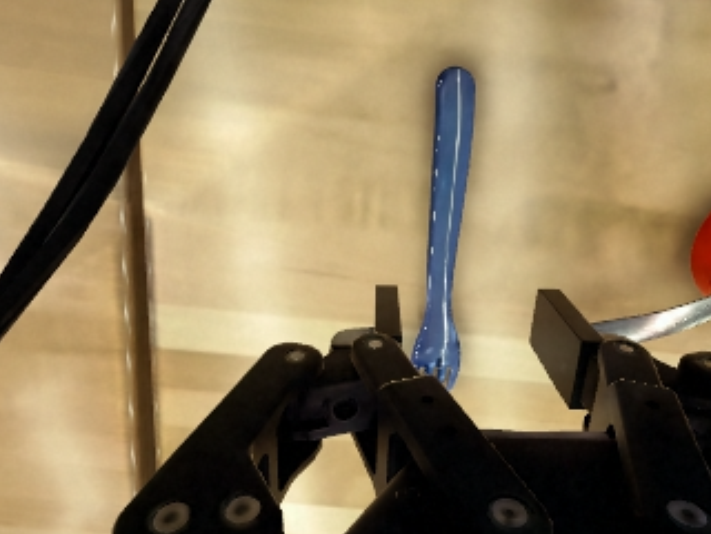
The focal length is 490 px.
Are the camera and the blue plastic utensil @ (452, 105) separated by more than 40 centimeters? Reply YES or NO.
NO
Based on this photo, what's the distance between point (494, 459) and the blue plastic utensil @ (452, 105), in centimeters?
17.4
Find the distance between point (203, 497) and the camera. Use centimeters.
7.7
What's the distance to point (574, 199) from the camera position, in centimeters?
24.0
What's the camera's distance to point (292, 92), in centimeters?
22.6
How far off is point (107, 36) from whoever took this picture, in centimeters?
21.7
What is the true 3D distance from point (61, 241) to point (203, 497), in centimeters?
5.0
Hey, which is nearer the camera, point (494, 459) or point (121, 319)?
point (494, 459)
